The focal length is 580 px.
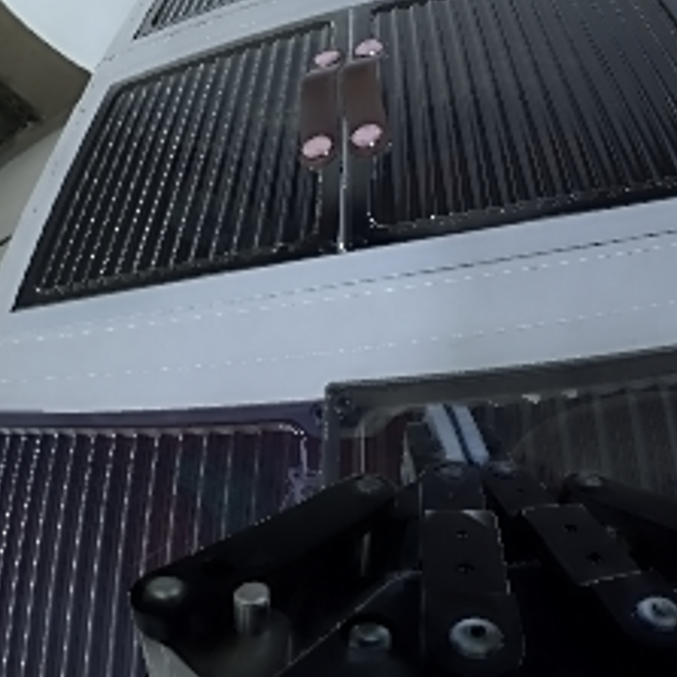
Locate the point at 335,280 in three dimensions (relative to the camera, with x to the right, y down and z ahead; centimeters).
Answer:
(-0.1, -2.3, 22.8)

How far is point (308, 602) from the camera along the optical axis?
0.323 ft

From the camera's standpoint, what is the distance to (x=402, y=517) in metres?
0.11

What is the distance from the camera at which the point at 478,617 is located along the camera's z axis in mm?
68

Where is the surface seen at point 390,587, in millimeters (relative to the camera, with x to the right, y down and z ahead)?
(8, 39, 86)

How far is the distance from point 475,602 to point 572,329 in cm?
13.5

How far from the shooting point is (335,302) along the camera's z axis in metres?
0.22

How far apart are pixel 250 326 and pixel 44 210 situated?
0.20 metres

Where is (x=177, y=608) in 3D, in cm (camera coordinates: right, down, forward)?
(-2.3, 3.9, 7.7)

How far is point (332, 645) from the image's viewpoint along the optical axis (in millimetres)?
73

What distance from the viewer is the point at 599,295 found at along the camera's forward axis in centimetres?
18.7

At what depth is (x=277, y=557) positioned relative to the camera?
0.299ft

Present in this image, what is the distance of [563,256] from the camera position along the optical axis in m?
0.20

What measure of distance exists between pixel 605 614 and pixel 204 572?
60mm

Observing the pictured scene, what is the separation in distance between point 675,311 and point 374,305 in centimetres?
10.9

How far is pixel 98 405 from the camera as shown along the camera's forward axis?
0.24 metres
